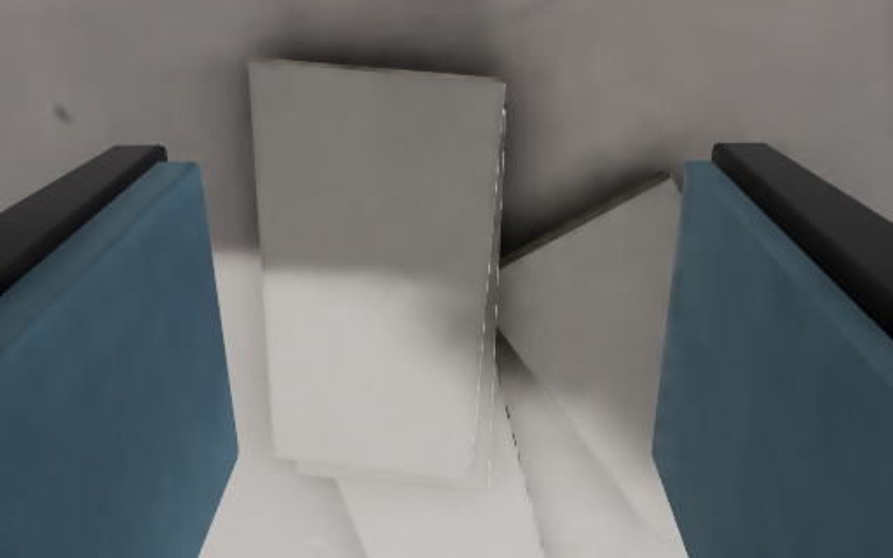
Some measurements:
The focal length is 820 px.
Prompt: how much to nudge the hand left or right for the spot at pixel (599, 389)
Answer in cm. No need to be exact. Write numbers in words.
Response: three centimetres right

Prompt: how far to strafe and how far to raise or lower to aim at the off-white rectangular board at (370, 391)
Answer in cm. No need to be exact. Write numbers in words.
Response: one centimetre left, then four centimetres down

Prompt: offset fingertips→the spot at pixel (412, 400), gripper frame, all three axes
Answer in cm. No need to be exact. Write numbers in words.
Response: one centimetre left, then four centimetres down, then five centimetres forward

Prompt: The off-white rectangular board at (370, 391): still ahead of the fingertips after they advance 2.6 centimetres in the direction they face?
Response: yes

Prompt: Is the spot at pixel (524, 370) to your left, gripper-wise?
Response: no

